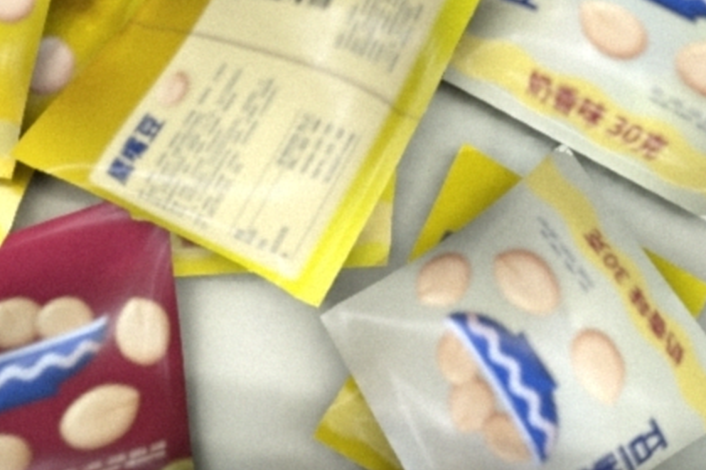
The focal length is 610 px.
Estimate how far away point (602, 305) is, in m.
0.182
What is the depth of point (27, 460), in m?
0.197
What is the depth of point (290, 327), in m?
0.214
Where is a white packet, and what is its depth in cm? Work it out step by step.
Position in the image: (524, 320)
Opposite edges: (398, 457), (660, 273)
Size in the image = sqrt((660 - 398)^2 + (457 - 273)^2) = 320 px
Real size: about 10.0 cm
Depth = focal length * real size / size in the image = 610 * 10.0 / 320 = 19.1 cm
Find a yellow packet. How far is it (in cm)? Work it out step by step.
Position in the image: (270, 118)
Opposite edges: (140, 5), (409, 139)
Size in the image = sqrt((409 - 140)^2 + (139 - 5)^2) = 301 px
Real size: about 9.6 cm
Depth = focal length * real size / size in the image = 610 * 9.6 / 301 = 19.5 cm
